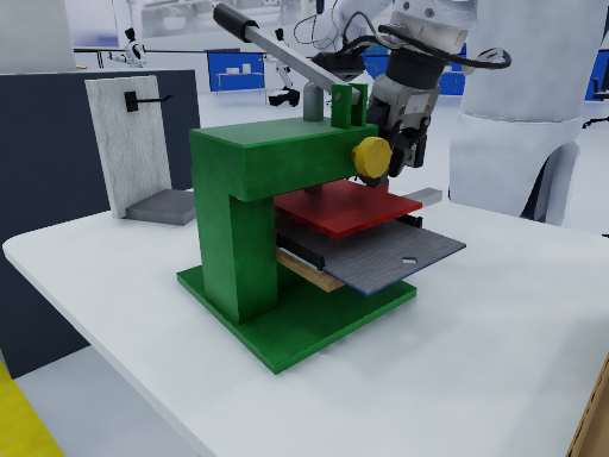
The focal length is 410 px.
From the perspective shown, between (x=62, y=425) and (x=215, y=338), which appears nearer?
(x=215, y=338)

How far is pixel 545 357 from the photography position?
1.171 feet

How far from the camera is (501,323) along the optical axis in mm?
403

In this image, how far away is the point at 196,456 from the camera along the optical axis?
3.344 ft

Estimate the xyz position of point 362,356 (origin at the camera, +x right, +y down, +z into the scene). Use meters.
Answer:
(0.051, 0.113, 0.359)

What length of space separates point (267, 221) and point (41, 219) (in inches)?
44.53

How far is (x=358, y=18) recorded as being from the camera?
0.991m

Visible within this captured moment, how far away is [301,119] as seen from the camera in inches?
16.33

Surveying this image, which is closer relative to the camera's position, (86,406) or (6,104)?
(6,104)

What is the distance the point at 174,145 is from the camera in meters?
1.455

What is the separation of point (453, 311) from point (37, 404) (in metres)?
1.277

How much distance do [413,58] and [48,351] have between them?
144.8 cm

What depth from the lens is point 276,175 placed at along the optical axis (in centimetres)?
32.2

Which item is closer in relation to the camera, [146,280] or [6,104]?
[146,280]

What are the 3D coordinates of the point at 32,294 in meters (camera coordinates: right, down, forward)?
(-0.837, 0.203, 1.248)

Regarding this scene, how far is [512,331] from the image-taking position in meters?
0.391

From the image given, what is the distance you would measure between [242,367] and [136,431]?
945 mm
